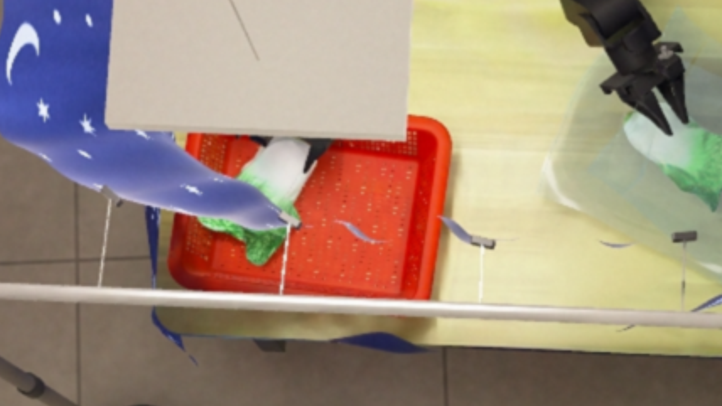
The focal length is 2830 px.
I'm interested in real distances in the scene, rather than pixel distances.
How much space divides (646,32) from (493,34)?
0.390 m

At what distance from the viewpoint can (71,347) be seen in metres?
4.653

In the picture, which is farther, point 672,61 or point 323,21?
point 672,61

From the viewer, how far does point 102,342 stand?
15.258 ft

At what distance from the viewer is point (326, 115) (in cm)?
236.1

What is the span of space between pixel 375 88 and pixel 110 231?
2363mm

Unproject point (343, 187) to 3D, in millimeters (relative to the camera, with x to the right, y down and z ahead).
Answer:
(-24, -21, 3903)

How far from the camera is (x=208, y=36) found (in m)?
2.380

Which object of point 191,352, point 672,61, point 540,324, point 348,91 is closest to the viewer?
point 348,91

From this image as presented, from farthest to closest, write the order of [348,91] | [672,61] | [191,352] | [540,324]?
1. [191,352]
2. [540,324]
3. [672,61]
4. [348,91]

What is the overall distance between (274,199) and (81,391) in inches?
36.62

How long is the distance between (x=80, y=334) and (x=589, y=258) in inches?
43.78

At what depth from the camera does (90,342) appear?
465.2 cm

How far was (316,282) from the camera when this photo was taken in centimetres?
388.3

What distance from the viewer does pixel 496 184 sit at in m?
3.895

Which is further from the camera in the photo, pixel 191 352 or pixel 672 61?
pixel 191 352

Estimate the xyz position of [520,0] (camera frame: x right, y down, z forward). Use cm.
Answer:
(22.2, -28.1, 393.9)

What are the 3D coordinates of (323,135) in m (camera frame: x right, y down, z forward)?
(-0.032, -0.057, 2.376)

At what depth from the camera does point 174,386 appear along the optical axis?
4630mm

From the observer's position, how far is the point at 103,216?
4688mm

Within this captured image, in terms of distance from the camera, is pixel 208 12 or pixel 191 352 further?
pixel 191 352

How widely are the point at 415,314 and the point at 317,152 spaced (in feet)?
3.267

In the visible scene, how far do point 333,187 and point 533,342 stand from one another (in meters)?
0.349
